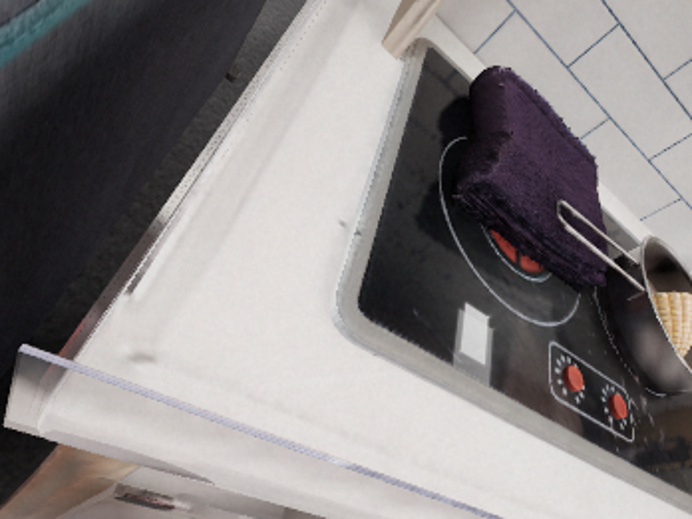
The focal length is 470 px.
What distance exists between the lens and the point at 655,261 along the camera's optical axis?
0.905 ft

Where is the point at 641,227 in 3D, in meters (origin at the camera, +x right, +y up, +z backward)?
(0.251, 0.027, -0.352)

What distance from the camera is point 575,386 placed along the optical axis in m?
0.192

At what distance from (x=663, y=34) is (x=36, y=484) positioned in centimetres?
41.7

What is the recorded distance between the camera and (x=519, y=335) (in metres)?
0.193

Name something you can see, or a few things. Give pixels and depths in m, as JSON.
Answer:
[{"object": "purple napkin", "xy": [494, 179], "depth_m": 0.191}, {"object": "silver metal pot", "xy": [661, 362], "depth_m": 0.217}]

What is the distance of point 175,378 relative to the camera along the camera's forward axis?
120 millimetres

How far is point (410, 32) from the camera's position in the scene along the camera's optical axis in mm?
233

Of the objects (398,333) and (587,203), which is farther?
(587,203)

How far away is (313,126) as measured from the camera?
0.188 m

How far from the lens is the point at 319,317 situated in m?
0.149

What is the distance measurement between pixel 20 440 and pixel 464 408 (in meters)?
0.658

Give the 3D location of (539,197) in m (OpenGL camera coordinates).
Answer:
(0.094, 0.028, -0.207)

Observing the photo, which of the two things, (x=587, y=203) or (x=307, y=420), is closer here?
(x=307, y=420)

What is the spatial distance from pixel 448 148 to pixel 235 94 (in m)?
0.950

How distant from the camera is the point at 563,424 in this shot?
0.595 feet

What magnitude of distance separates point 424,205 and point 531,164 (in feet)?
0.208
